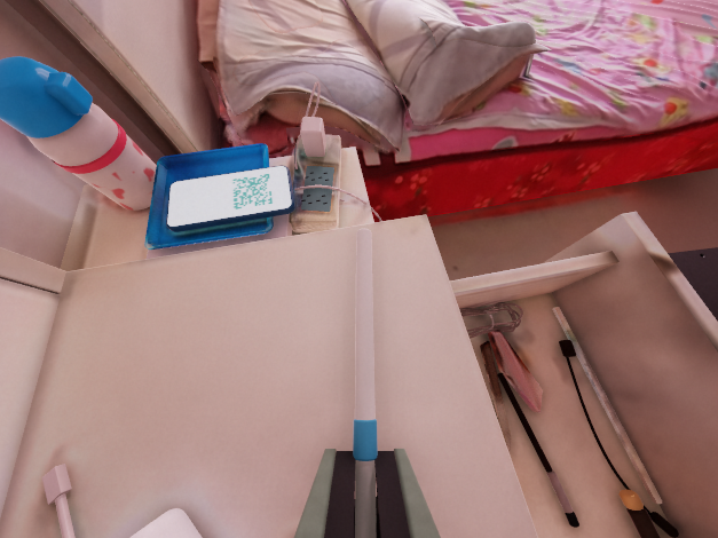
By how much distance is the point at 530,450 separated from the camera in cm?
25.6

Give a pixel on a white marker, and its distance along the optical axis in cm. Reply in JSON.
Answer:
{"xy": [365, 314], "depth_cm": 11.8}

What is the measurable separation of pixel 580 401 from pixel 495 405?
9.0 centimetres

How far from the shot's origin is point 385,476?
0.290 ft

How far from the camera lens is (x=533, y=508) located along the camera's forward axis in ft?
0.785

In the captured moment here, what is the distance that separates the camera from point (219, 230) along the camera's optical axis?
32.1 centimetres

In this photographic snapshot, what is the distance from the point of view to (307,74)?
459 millimetres

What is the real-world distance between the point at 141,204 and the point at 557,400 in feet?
1.870

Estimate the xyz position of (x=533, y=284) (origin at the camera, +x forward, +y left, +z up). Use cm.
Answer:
(25.0, -16.7, -1.3)

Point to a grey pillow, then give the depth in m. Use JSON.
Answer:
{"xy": [434, 76], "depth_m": 0.533}

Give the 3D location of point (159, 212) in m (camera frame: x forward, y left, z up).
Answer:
(0.329, 0.256, 0.074)

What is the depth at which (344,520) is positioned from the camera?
0.073m

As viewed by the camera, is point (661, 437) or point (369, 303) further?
point (661, 437)

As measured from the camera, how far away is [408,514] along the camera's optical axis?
0.074m

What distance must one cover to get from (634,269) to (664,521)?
220 millimetres

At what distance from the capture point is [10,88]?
0.228 metres

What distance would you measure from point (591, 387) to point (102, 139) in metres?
0.600

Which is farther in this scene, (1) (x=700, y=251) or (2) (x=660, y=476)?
(1) (x=700, y=251)

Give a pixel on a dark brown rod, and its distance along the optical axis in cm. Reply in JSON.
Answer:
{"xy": [634, 504], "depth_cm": 23.0}

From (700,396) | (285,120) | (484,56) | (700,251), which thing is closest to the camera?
(700,396)
